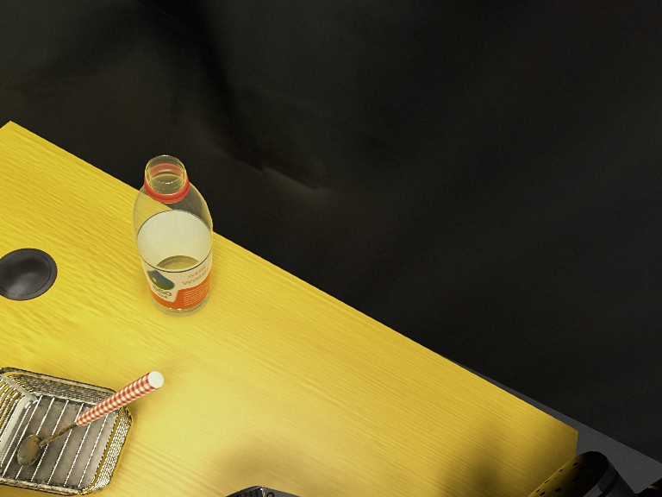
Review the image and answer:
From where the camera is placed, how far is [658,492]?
326 millimetres

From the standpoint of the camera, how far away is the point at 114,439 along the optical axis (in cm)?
35.3

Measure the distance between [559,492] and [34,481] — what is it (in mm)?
425

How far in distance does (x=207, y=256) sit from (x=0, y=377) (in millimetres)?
178

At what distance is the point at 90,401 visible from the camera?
0.41m

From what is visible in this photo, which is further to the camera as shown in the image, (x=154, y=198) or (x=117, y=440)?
(x=117, y=440)

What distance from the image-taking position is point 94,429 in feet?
1.36

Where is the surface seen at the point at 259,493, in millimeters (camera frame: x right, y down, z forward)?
(-49, 168, 309)

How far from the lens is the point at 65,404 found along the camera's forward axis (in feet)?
1.34

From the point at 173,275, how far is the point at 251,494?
0.616 ft

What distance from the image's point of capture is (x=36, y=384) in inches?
14.74

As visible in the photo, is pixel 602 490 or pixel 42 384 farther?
pixel 42 384

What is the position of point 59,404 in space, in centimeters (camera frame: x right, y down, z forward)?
(-25.2, 14.4, 41.8)

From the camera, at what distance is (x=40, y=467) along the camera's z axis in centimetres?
39.3

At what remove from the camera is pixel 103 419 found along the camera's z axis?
42.2cm

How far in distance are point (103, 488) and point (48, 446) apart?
69mm

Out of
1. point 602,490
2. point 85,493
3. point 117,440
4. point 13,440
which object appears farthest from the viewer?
point 13,440
